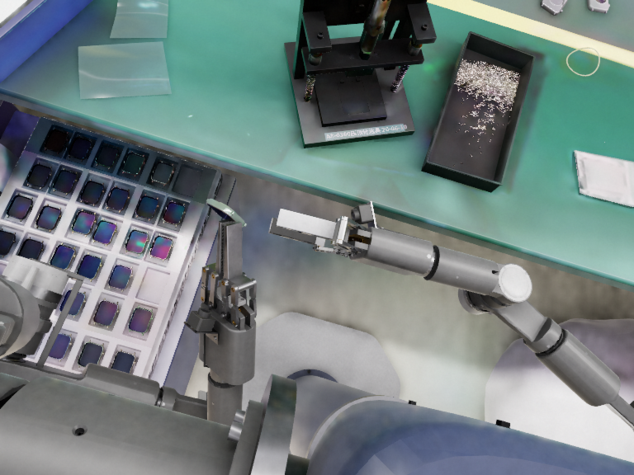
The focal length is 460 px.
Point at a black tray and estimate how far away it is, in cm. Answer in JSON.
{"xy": [455, 146], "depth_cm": 72.6}
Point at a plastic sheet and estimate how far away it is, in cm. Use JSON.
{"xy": [125, 75], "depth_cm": 68.4}
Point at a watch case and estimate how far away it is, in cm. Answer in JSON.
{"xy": [214, 205], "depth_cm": 54.8}
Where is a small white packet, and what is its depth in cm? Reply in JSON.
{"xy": [595, 172], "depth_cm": 74.1}
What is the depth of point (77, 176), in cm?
96.5
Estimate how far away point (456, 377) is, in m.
1.399
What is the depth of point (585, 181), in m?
0.735
